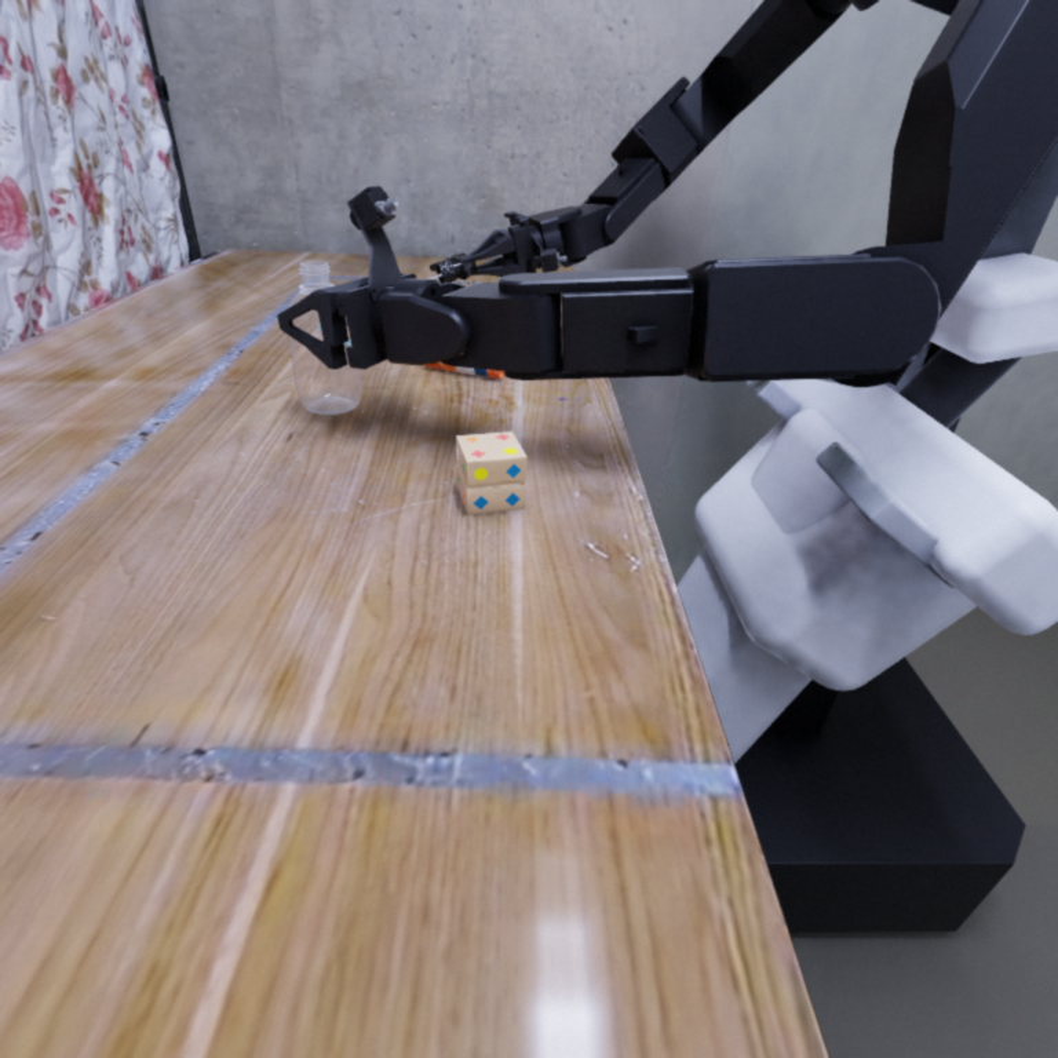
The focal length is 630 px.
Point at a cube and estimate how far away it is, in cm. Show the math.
Location: (491, 469)
Opposite edges: (489, 434), (495, 512)
Apparent size = √((495 − 489)² + (512 − 434)²) = 78 px
Real size ≈ 6.4 cm
Distance = focal length × real size / apparent size = 630 × 6.4 / 78 = 51.7 cm
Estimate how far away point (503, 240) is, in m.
0.93
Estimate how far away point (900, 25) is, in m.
1.15
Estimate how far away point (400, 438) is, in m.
0.61
